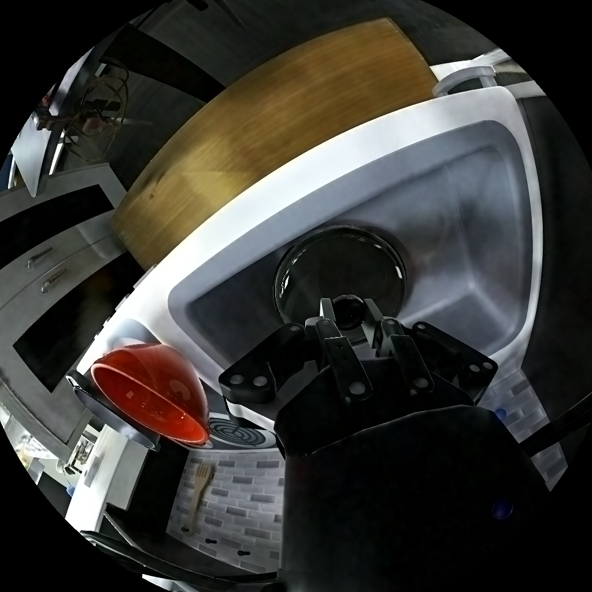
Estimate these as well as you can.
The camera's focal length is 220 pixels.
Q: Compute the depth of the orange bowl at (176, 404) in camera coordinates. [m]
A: Its depth is about 0.11 m.
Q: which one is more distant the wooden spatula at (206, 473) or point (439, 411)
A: The wooden spatula at (206, 473), it's more distant.
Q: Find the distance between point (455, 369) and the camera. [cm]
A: Estimated at 10 cm.
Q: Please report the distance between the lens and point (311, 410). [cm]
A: Maybe 7 cm.
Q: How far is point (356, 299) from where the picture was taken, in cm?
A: 15 cm or so.
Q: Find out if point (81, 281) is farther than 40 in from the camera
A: no
